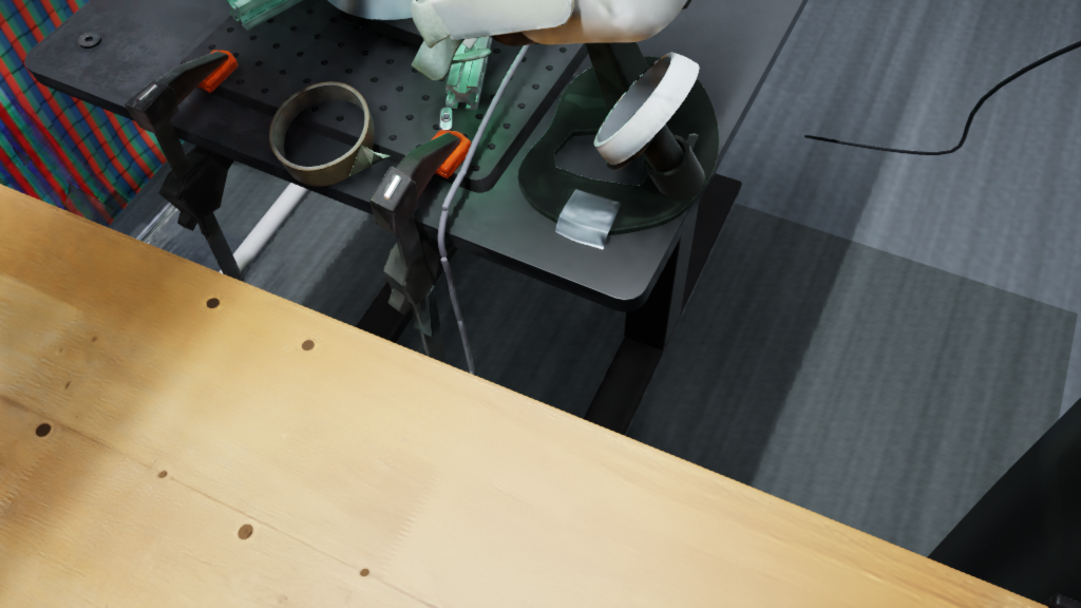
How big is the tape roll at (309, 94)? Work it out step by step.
True size ≈ 8.0 cm
Edge pixels: (276, 157), (369, 111)
Apparent size = √((369 − 276)² + (157 − 111)²) = 104 px
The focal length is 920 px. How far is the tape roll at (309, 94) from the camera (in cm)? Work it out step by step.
Depth = focal length × true size / apparent size = 920 × 8.0 / 104 = 70.8 cm
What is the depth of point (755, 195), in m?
1.809
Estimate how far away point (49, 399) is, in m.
0.600
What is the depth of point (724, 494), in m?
0.548
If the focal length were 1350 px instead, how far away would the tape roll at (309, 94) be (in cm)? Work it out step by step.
Depth = focal length × true size / apparent size = 1350 × 8.0 / 104 = 103.8 cm
